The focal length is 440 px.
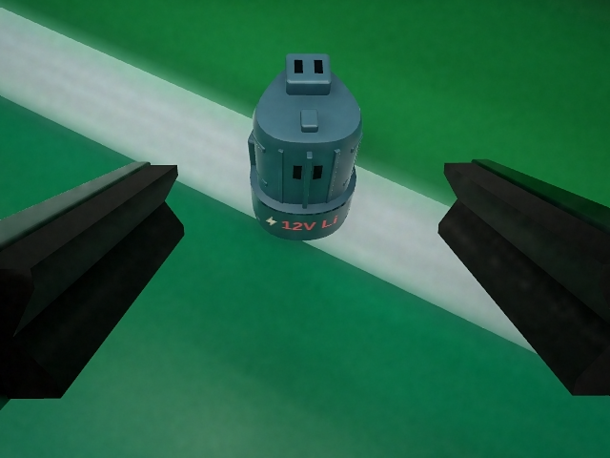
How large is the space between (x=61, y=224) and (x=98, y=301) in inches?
0.58

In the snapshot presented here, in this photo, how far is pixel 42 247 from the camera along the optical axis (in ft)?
0.204

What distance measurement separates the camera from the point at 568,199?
8.0cm

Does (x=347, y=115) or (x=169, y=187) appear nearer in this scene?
(x=169, y=187)

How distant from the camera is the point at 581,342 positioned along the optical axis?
0.063 metres

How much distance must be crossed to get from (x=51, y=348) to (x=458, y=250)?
87 millimetres

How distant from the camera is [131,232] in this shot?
0.322 feet

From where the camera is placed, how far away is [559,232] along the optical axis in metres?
0.066

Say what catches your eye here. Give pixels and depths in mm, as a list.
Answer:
- blue cylinder [289, 193]: 168 mm

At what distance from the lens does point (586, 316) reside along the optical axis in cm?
6.4

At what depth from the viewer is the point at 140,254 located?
0.097 metres

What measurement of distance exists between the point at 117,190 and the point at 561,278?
0.278 ft

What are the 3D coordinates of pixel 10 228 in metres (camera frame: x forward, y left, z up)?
(0.067, 0.045, 0.000)

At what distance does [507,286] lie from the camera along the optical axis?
0.084 m

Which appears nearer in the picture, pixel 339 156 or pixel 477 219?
pixel 477 219

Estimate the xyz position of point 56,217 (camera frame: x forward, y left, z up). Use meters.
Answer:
(0.075, 0.042, 0.002)

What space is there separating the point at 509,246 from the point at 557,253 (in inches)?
0.97

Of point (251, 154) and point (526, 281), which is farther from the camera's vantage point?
point (251, 154)
